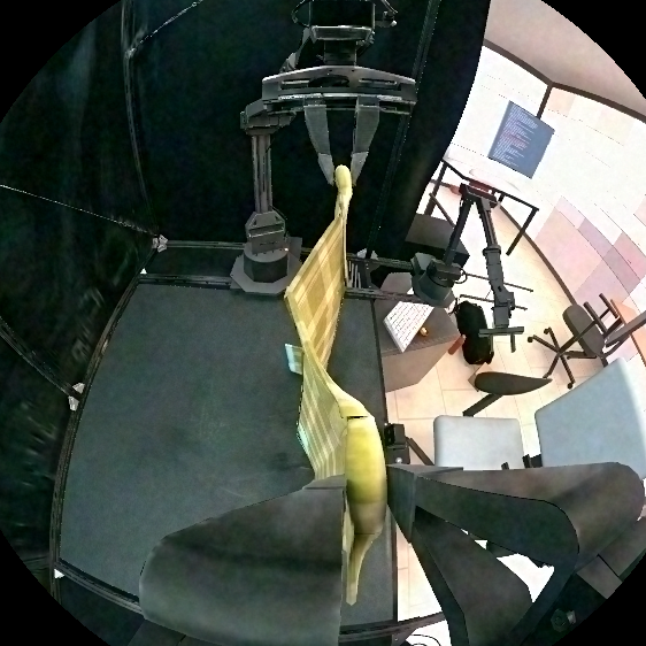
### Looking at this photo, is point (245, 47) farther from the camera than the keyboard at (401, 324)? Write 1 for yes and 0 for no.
0

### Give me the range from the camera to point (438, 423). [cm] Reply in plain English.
Point (438, 423) has a depth from the camera of 89.5 centimetres.

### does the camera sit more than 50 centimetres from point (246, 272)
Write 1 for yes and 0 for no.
1

